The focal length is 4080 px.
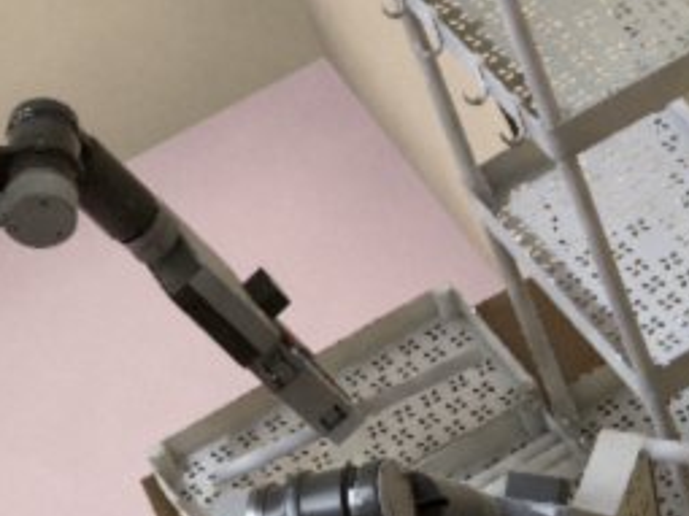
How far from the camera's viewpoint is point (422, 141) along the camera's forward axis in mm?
4937

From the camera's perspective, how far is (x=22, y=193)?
323.4 centimetres

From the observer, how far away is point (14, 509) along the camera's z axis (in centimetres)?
488.9

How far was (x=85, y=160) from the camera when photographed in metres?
3.337

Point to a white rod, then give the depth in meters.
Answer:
[371, 406], 3.560 meters

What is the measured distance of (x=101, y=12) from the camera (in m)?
5.171

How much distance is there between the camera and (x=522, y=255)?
3.342 meters

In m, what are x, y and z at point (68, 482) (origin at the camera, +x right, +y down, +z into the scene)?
(-0.330, 0.268, 4.894)

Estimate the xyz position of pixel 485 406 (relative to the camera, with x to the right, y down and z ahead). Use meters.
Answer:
(0.126, 0.133, 3.662)

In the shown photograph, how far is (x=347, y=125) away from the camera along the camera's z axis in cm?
522.6

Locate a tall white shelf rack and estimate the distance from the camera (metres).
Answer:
[649, 98], 3.031 metres

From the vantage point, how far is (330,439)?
3514mm

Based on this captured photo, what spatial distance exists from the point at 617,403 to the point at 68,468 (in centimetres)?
143.1

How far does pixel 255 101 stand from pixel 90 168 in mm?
1992
